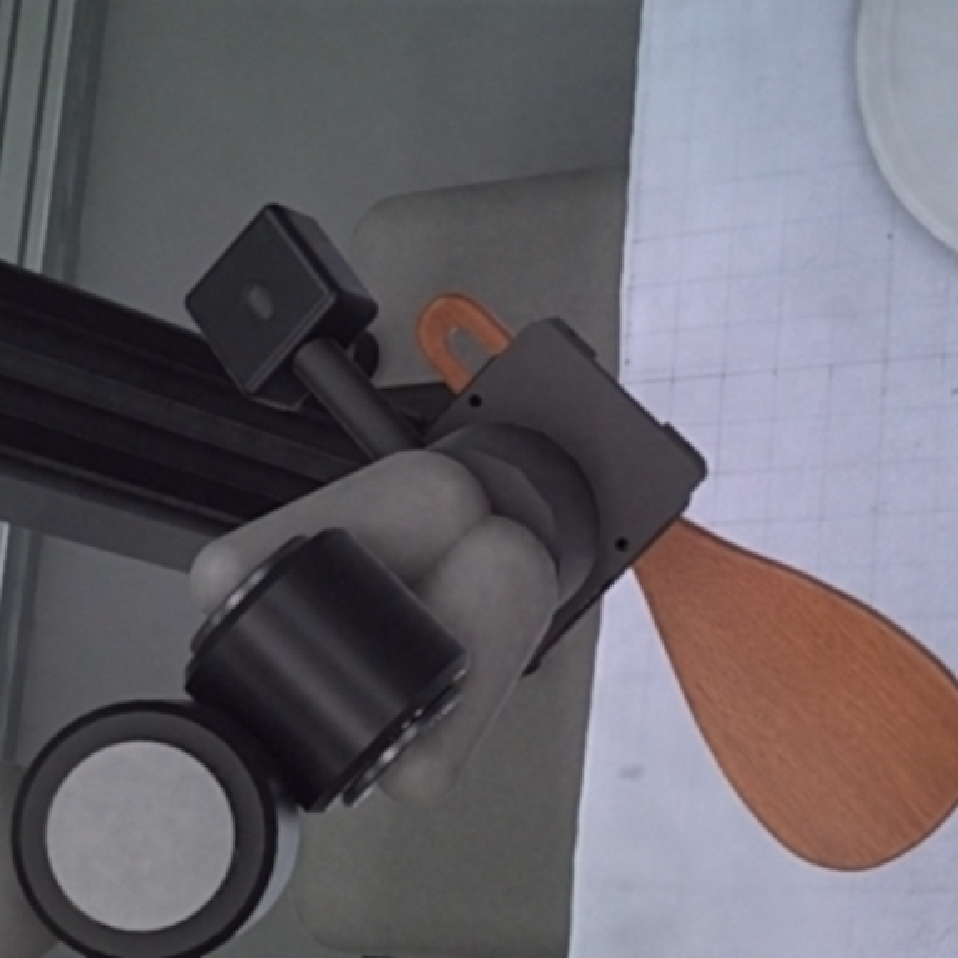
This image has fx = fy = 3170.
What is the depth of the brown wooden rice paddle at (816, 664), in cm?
99.9
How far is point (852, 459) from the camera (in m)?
1.174
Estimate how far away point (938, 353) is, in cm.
116.2
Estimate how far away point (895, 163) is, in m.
1.176
